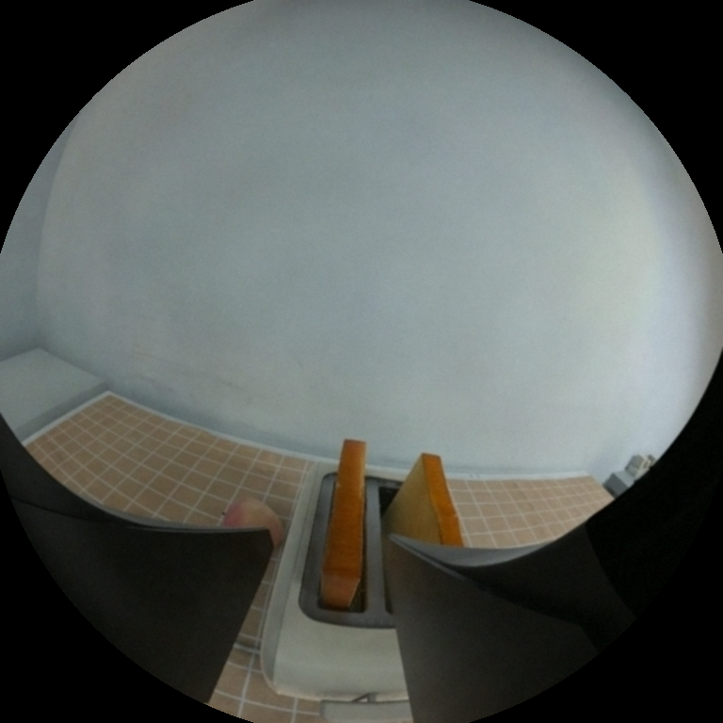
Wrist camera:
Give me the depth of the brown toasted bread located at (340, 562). 96 millimeters
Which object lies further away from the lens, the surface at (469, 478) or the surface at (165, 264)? The surface at (469, 478)
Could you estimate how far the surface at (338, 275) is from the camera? 409 millimeters
